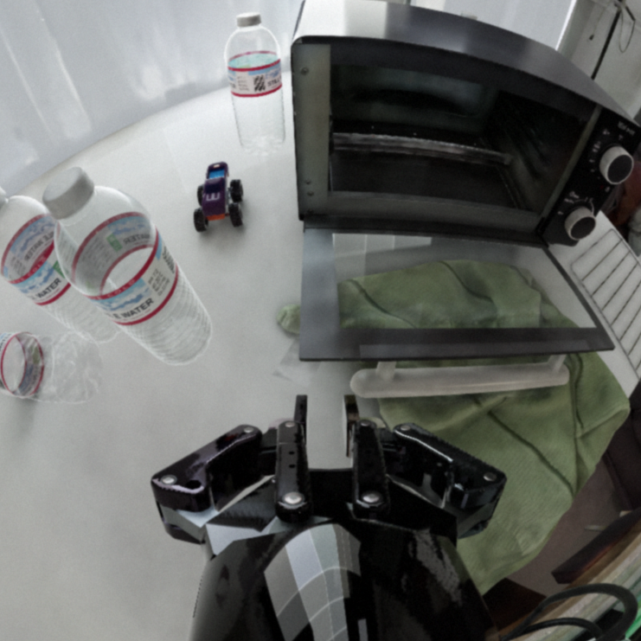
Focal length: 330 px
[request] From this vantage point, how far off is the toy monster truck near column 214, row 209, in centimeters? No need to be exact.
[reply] 31
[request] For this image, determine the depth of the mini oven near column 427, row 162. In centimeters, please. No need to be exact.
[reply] 37
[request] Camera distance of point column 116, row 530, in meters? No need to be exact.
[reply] 0.21
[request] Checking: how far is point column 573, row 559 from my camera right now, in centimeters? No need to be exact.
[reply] 27
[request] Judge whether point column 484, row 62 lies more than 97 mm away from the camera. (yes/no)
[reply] yes
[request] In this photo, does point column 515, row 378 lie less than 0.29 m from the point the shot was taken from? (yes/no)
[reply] yes
